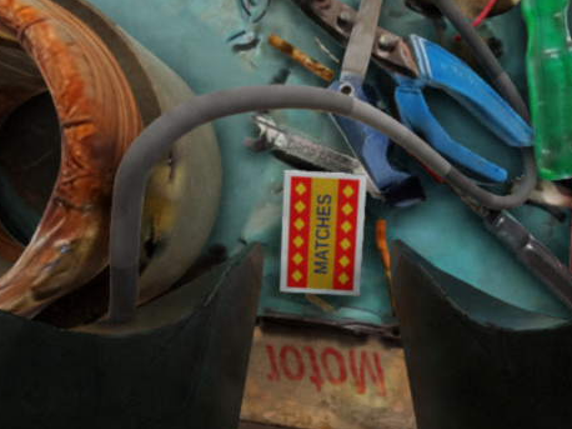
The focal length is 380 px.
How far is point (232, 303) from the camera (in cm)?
11.0
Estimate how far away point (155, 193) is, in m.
0.12
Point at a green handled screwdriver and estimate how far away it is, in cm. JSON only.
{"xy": [542, 56], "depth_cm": 15.3}
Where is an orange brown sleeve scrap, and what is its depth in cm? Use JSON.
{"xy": [286, 49], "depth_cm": 16.3}
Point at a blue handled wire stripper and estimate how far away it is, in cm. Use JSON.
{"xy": [407, 53], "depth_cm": 15.9}
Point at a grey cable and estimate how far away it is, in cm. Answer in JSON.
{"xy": [121, 290], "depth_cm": 10.8}
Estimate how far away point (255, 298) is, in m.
0.14
